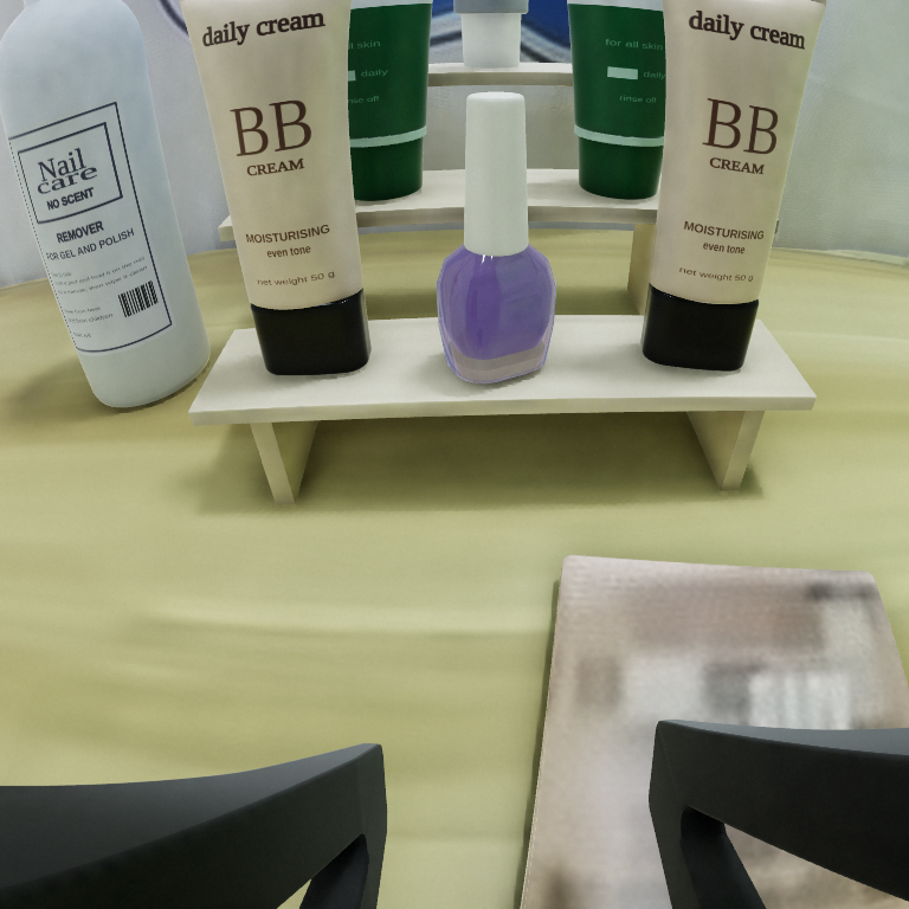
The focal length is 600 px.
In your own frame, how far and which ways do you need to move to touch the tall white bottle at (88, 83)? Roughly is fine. Left 14 centimeters; up 17 centimeters; forward 8 centimeters.
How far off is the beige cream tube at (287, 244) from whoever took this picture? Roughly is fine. 15 centimeters.
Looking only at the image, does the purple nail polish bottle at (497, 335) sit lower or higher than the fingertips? Higher.
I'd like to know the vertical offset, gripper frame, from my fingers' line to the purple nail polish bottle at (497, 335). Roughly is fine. Up 8 centimeters.
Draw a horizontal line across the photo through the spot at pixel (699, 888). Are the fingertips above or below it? Above.
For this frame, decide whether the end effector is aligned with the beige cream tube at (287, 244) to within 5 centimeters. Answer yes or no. No.
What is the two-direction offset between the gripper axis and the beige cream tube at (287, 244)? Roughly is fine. Left 6 centimeters; up 10 centimeters.
